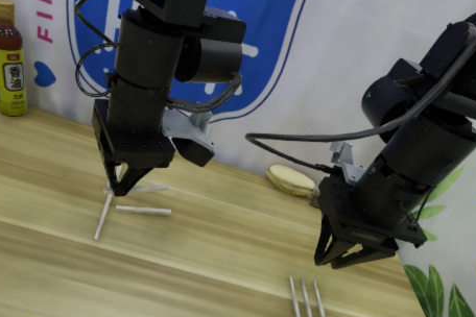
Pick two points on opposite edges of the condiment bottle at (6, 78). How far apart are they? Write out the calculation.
True span ≈ 15.4 cm
Endpoints: (3, 25), (9, 116)
Span in the image = sqrt((9 - 3)^2 + (116 - 25)^2) = 91 px
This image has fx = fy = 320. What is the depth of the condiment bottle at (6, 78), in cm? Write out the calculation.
Distance from the camera = focal length * true span / span in the image = 320 * 15.4 / 91 = 54.2 cm
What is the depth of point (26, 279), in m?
0.368
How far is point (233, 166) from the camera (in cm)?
67.5
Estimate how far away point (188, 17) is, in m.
0.256
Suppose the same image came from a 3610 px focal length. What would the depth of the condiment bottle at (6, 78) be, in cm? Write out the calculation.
Distance from the camera = focal length * true span / span in the image = 3610 * 15.4 / 91 = 610.9 cm
